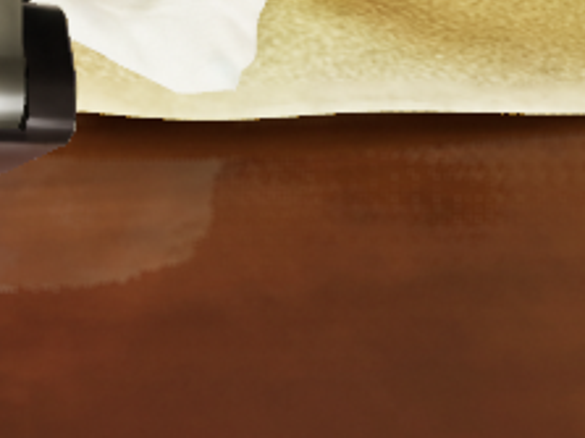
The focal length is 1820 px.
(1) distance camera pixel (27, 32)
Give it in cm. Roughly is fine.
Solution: 28 centimeters
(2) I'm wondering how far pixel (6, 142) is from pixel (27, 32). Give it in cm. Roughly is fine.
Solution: 2 centimeters
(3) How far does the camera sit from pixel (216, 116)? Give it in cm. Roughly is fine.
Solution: 47 centimeters
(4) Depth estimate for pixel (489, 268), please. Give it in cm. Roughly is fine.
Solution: 46 centimeters
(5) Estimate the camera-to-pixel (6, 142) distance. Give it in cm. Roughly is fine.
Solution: 28 centimeters
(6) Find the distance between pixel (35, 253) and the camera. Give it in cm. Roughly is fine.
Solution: 43 centimeters
